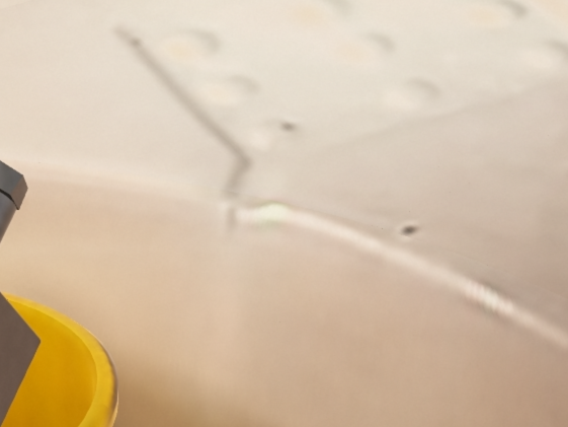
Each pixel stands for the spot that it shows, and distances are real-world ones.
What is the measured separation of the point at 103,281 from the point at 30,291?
17mm

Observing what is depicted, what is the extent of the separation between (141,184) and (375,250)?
5.4 cm

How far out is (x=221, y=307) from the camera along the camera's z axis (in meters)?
0.818

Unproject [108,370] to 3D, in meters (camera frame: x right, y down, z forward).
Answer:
(-0.035, 0.031, 0.755)

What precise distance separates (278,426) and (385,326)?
3.8cm

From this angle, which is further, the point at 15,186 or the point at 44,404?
the point at 44,404

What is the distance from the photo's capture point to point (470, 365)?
0.796m

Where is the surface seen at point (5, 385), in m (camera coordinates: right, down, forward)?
(-0.048, 0.030, 0.657)

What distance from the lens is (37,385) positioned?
2.601ft

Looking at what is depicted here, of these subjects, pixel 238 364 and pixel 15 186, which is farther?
pixel 238 364

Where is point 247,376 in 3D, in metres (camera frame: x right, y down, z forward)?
(-0.008, 0.036, 0.823)

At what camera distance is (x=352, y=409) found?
81.5 centimetres

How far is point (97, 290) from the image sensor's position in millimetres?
823

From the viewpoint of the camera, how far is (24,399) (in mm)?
798

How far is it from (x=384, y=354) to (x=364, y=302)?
0.47 inches

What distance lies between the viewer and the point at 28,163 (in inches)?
32.21

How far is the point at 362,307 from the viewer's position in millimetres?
805

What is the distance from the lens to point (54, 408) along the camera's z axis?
2.587 feet

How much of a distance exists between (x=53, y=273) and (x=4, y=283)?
1.1 centimetres

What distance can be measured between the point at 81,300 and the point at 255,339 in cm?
4.0
